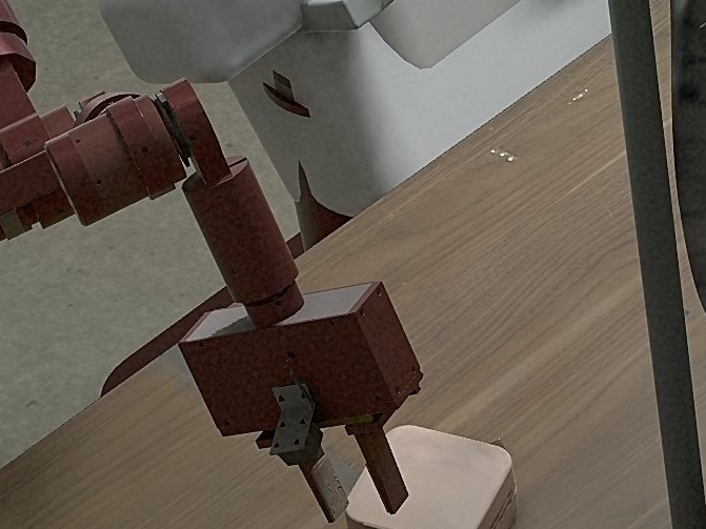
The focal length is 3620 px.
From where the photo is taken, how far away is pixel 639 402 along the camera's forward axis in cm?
262.6

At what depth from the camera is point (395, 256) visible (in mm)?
2772

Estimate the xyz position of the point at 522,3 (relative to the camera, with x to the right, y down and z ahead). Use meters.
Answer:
(0.150, -0.232, 3.215)

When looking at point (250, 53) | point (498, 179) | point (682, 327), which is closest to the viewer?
point (682, 327)

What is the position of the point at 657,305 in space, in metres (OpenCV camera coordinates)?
(0.151, 0.020, 1.796)

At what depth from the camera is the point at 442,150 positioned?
3176mm

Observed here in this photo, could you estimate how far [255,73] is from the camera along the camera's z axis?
320.8cm

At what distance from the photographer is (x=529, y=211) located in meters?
2.79

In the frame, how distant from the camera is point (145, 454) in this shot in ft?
8.71

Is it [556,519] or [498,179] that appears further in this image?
[498,179]

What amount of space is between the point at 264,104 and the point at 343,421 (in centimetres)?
91.0

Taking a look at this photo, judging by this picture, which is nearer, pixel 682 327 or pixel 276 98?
pixel 682 327

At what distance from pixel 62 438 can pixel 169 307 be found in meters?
1.36

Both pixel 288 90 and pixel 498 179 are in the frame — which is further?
pixel 288 90

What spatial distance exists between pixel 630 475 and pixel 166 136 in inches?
19.32

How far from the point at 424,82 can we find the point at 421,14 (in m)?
0.06

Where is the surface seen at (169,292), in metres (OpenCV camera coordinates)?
(-0.205, 0.032, 4.049)

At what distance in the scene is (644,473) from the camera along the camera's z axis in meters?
2.58

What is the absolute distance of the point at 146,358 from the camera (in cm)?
364.7

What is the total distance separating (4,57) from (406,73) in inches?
24.78

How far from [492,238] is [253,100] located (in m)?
0.53

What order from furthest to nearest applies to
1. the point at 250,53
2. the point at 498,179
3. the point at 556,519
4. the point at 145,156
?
the point at 250,53
the point at 498,179
the point at 556,519
the point at 145,156

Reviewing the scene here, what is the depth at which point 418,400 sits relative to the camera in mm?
2657
